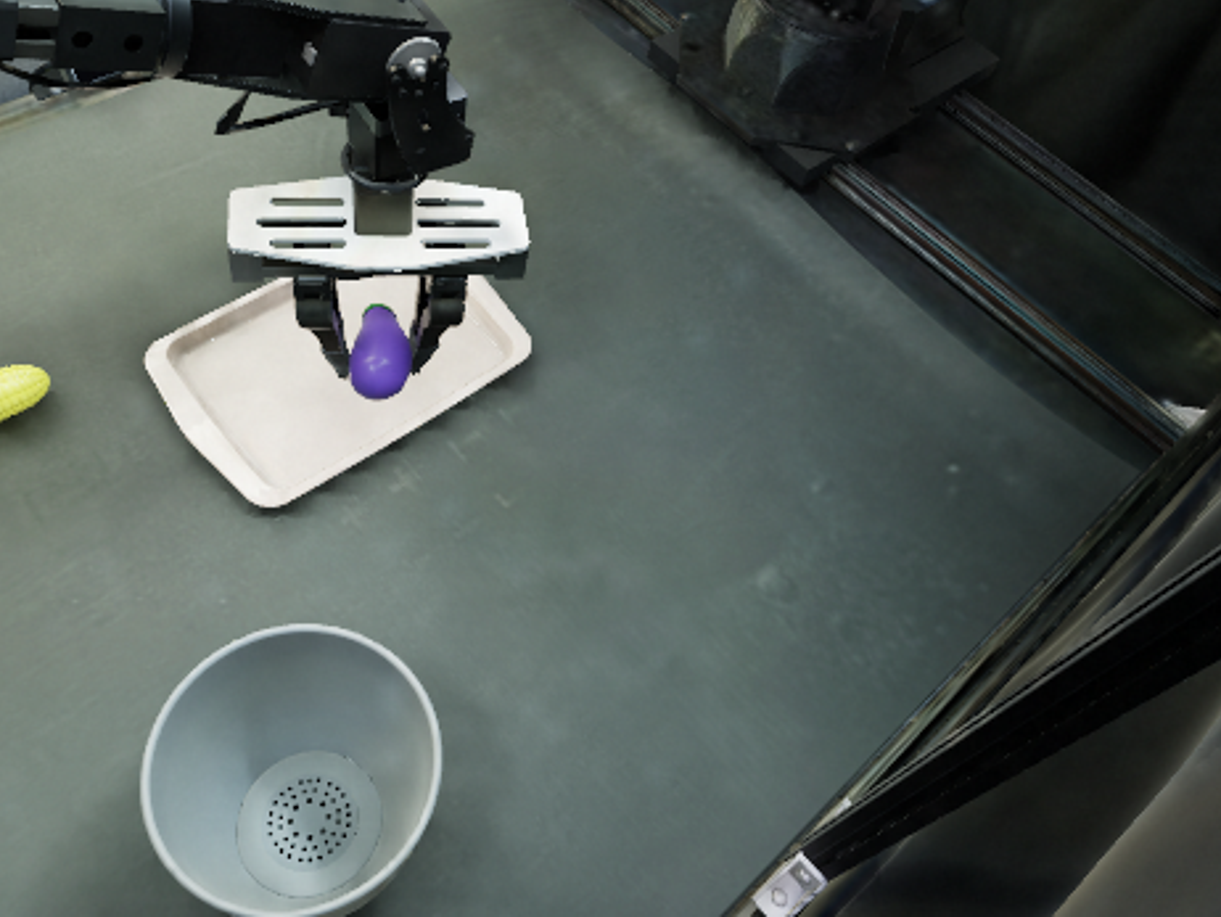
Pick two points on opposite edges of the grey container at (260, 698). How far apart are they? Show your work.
Real size ≈ 12.4 cm
Edges: (140, 770), (440, 770)
Apparent size = 440 − 140 = 300 px
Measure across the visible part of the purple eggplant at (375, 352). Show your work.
Real size ≈ 3.4 cm
Edges: (351, 352), (412, 352)
Apparent size = 412 − 351 = 61 px
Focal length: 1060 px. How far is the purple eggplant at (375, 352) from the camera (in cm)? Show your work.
Distance = focal length × real size / apparent size = 1060 × 3.4 / 61 = 59.1 cm
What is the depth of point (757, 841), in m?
0.569
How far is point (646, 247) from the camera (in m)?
0.803
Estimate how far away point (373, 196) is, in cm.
51.0
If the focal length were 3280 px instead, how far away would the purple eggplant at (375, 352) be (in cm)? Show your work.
Distance = focal length × real size / apparent size = 3280 × 3.4 / 61 = 182.8 cm
